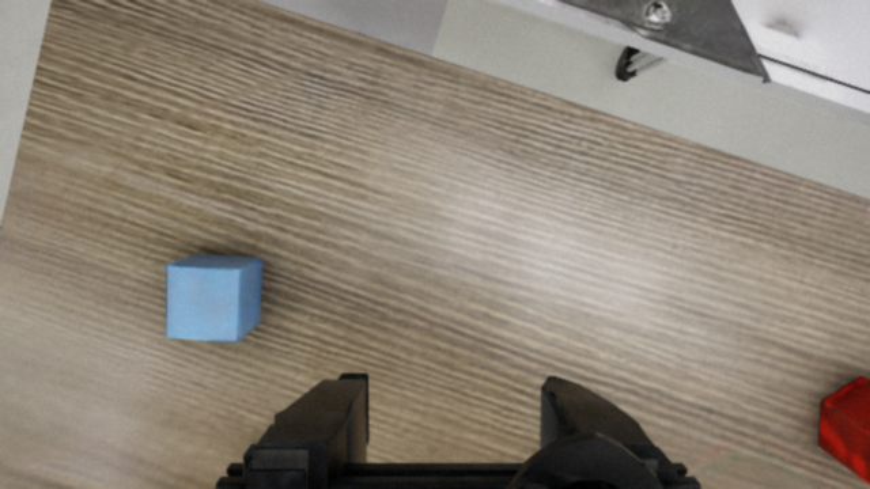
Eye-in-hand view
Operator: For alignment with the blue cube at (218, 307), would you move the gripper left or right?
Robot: left
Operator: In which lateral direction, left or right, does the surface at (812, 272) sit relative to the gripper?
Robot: right
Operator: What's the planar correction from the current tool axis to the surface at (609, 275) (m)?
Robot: right: 0.071 metres / up: 0.027 metres
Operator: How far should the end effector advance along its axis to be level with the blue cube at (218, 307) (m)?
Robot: 0.068 metres
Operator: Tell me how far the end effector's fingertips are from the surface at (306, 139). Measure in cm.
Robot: 14.1 centimetres
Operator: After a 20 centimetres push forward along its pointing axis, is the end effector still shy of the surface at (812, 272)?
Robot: no
